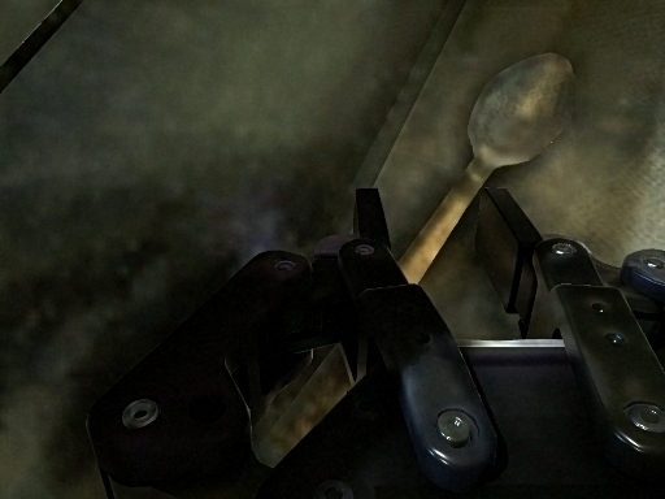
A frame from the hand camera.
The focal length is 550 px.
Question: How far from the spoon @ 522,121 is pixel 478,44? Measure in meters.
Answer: Roughly 0.042 meters.

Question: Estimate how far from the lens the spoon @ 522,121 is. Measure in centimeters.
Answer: About 19.9 centimeters.

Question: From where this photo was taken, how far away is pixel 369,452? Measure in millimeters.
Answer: The camera is 78 millimeters from pixel 369,452.

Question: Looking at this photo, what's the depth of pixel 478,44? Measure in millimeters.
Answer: Approximately 219 millimeters.

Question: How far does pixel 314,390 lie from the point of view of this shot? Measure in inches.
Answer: It's about 6.3 inches away.

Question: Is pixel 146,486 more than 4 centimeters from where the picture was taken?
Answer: yes

